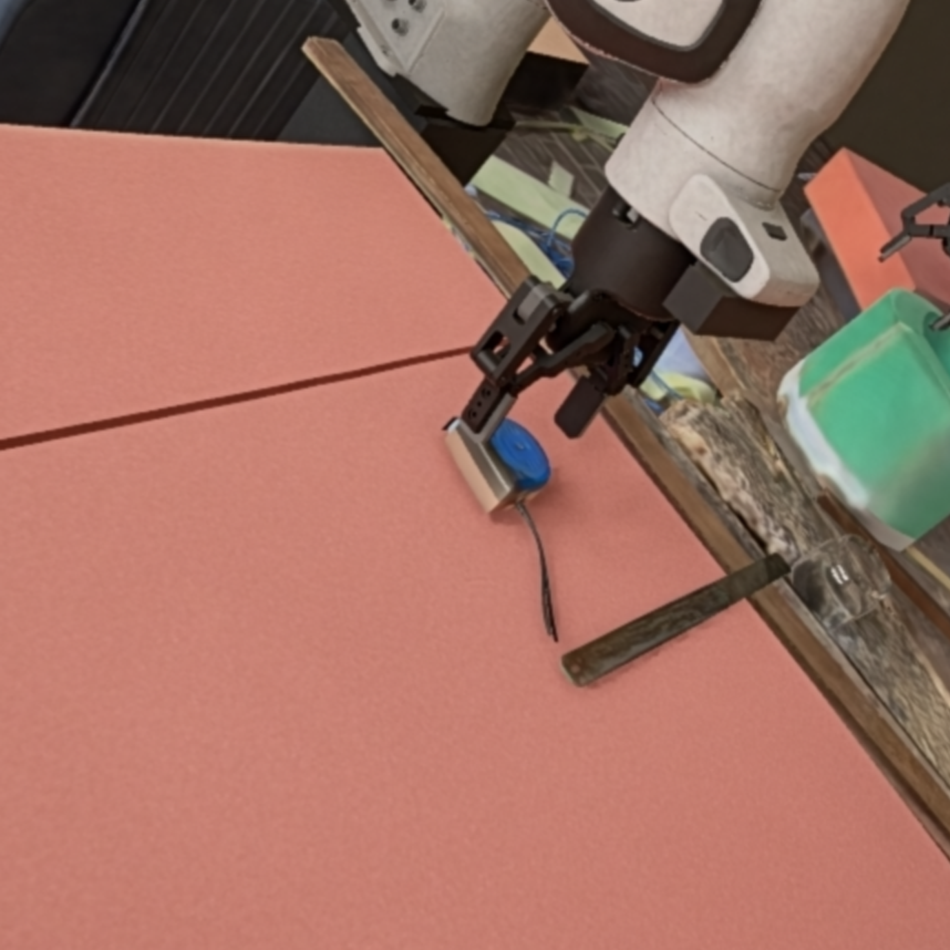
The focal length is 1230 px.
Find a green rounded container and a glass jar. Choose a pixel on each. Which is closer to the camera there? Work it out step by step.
Green rounded container: pixel (898, 447), depth ≈ 127.0 cm
Glass jar: pixel (854, 577), depth ≈ 111.0 cm
Comparison: 111.0 < 127.0
Closer to the camera: glass jar
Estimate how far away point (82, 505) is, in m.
0.544
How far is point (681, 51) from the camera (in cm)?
58.6
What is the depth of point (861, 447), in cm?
128.6
